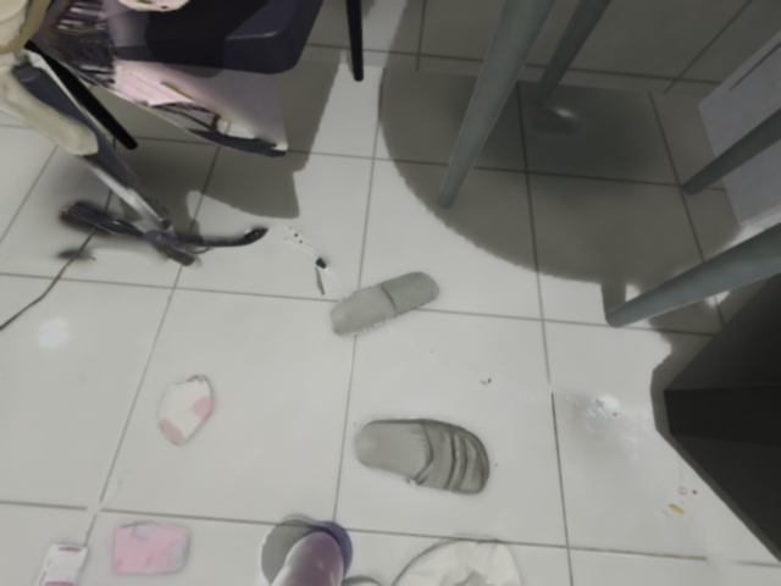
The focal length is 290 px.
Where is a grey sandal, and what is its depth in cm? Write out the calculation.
Location: (348, 315)
Endpoints: (330, 324), (431, 279)
Size in pixels = √((431 − 330)² + (324 − 279)²) = 111 px
Actual size ≈ 27.1 cm
Distance = focal length × actual size ÷ size in pixels = 290 × 27.1 ÷ 111 = 70.8 cm
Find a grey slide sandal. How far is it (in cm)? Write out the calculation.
Location: (431, 446)
Endpoints: (356, 440), (489, 463)
Size in pixels = √((489 − 356)² + (463 − 440)²) = 135 px
Actual size ≈ 27.5 cm
Distance = focal length × actual size ÷ size in pixels = 290 × 27.5 ÷ 135 = 59.1 cm
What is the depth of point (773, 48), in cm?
80.2
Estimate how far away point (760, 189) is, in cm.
79.8
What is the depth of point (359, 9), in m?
0.809
